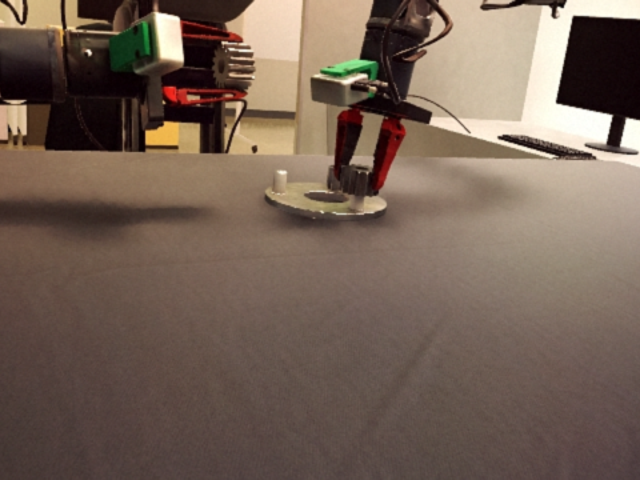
Operator: which one is more distant the planetary gear seen at 350,183 or the keyboard seen at 523,140
Robot: the keyboard
Operator: which one is more distant the point at 472,408 or the silver carrier plate seen at 299,202
Robot: the silver carrier plate seen at 299,202
Operator: which one is more distant the point at 388,104 or the point at 140,434
Robot: the point at 388,104
